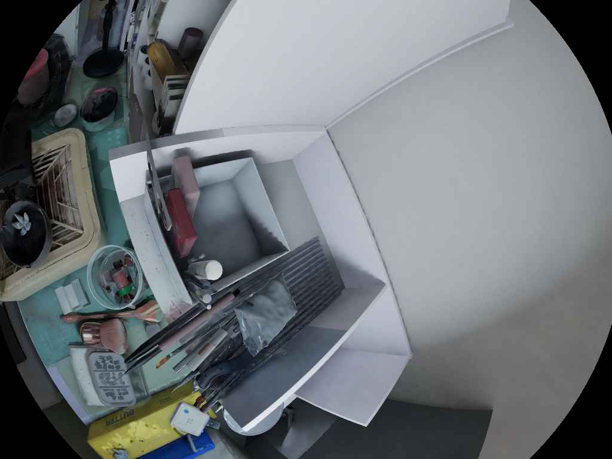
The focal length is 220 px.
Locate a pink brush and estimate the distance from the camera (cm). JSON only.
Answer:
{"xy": [116, 334], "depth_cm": 20.3}

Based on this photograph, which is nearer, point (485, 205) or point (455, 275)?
point (485, 205)

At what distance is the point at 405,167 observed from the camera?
19.9 centimetres

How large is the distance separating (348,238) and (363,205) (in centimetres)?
4.2

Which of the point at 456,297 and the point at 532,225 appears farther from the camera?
the point at 456,297

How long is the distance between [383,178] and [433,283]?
131 mm

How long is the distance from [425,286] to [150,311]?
38.6 cm

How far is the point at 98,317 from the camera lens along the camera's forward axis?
0.694 feet

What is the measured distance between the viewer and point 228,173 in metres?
0.19

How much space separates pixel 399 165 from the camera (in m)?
0.20

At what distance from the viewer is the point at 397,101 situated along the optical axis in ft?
0.58

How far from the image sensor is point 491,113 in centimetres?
12.3

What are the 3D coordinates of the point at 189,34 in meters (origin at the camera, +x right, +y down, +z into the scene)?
(-0.117, -0.196, 0.137)

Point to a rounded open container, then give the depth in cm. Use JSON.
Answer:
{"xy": [105, 104], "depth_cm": 26.1}

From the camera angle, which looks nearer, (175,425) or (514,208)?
(514,208)

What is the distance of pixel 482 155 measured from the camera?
0.14 meters

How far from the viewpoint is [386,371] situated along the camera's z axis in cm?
24.1

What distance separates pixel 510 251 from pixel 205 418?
0.44 meters

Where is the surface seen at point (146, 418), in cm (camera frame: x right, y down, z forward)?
(-23.5, 27.8, 17.5)
